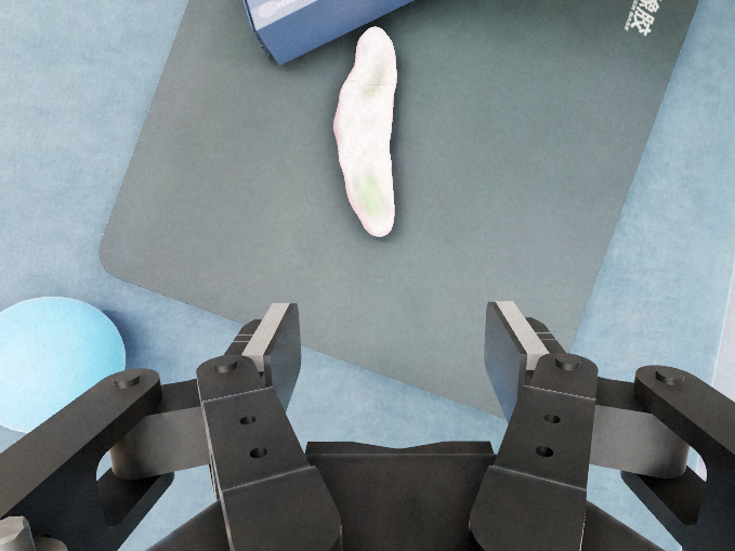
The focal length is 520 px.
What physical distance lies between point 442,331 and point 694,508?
6.92 inches

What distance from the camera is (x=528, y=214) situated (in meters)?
0.269

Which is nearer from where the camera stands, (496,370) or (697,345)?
(496,370)

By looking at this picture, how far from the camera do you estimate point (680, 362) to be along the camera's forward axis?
0.267 m

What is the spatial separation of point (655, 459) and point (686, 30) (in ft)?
0.834

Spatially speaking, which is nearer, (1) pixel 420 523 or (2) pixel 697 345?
(1) pixel 420 523

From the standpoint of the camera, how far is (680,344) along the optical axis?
10.53 inches

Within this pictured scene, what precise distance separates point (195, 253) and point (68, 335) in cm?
7.1

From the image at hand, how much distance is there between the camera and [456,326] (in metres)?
0.270

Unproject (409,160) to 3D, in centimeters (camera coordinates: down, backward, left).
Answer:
(-5.9, -27.2, -2.2)

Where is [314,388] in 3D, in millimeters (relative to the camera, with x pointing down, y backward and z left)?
(59, -275, 28)

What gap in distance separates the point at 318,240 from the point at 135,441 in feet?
0.581

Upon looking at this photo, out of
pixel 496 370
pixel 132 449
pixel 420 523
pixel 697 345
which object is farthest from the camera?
pixel 697 345

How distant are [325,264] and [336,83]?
0.309 feet

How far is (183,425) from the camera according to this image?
107 millimetres

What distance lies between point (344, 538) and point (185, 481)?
0.240 meters

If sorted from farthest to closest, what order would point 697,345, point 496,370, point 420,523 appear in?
point 697,345 → point 496,370 → point 420,523

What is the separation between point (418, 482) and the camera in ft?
0.255

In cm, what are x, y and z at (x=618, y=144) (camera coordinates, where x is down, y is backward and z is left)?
(-6.7, -26.7, -12.9)

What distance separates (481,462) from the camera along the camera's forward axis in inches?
3.21

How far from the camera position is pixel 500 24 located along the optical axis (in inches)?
10.64

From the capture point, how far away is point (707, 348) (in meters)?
0.267

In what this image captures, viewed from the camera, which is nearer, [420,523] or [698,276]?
[420,523]
